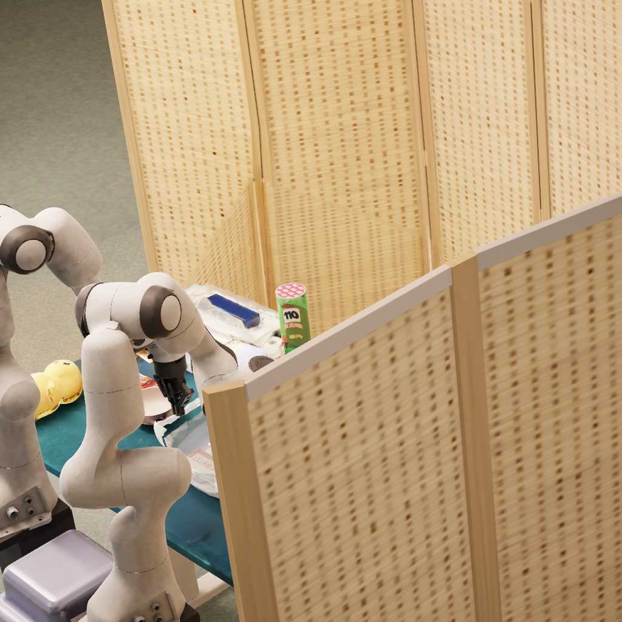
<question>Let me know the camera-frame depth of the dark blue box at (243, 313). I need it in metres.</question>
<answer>4.61</answer>
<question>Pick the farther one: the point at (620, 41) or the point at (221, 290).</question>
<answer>point at (221, 290)</answer>
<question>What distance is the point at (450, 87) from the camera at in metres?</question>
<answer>4.84</answer>
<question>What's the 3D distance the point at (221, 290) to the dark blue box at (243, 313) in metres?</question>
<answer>0.19</answer>
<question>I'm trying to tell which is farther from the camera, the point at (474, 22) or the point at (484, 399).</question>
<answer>point at (474, 22)</answer>
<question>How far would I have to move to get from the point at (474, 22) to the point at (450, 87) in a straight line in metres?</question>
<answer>0.25</answer>
